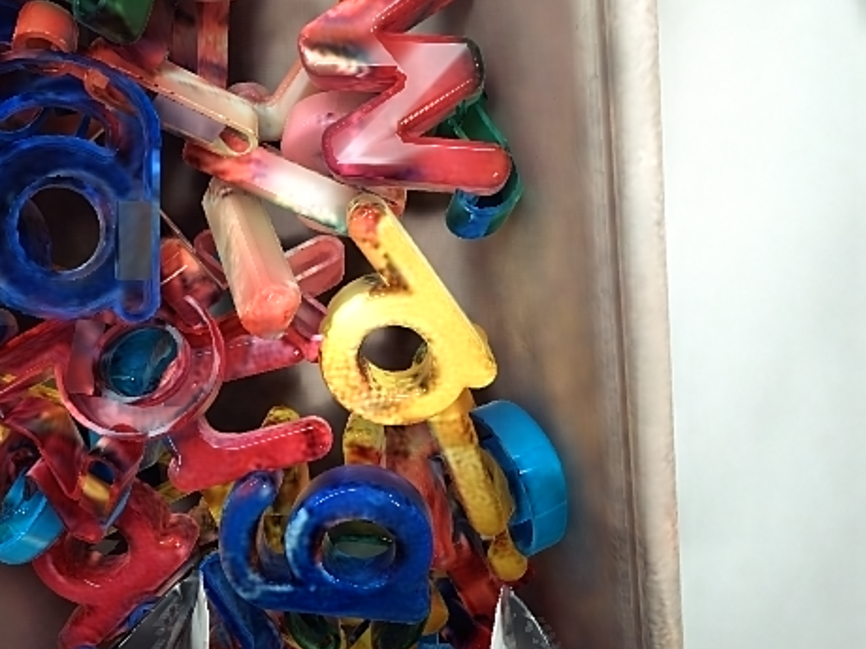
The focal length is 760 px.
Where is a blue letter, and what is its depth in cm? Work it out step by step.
Position in the image: (373, 585)
Edge pixels: (218, 528), (434, 548)
Apparent size = sqrt((434 - 218)^2 + (548 - 528)^2) = 217 px
Real size ≈ 3.2 cm
Depth = focal length * real size / apparent size = 760 * 3.2 / 217 = 11.2 cm
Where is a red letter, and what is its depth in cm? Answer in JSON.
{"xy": [373, 142], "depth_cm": 9.9}
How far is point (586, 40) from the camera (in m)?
0.083
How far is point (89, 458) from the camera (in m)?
0.104
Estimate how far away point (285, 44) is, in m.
0.121
